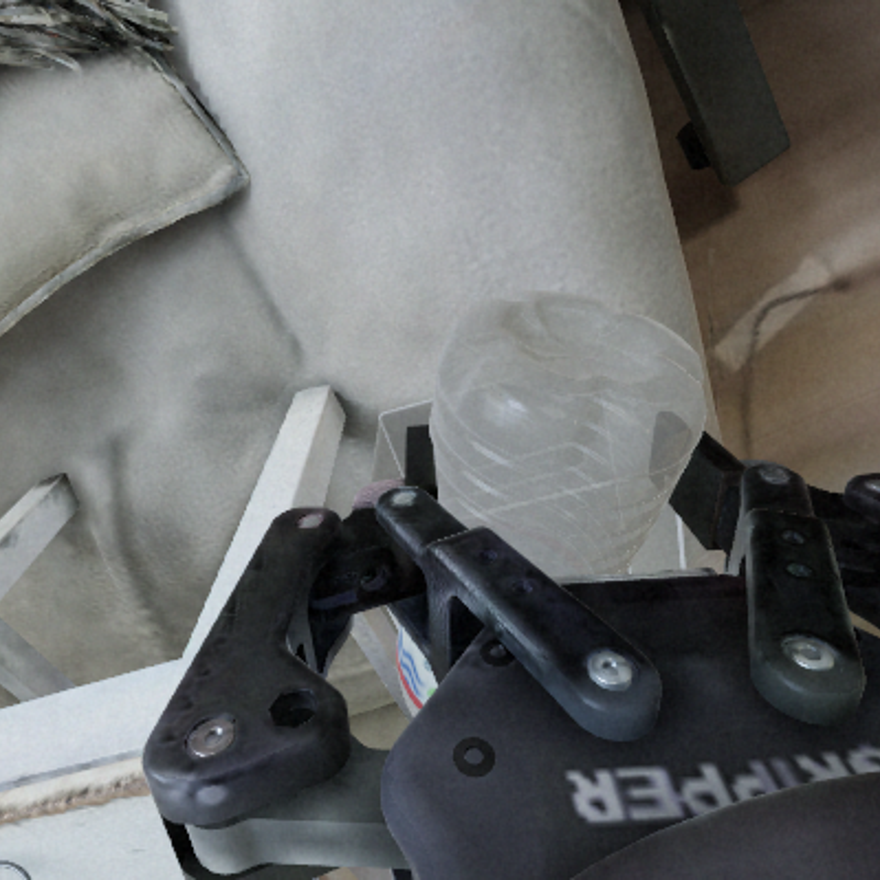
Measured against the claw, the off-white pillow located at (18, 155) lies left.
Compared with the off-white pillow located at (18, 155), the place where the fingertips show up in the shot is lower.
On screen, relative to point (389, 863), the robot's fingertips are higher.
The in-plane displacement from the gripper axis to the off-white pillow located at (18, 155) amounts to 22.1 cm to the left and 7.8 cm up.
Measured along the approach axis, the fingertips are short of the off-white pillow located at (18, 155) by 16.5 cm.
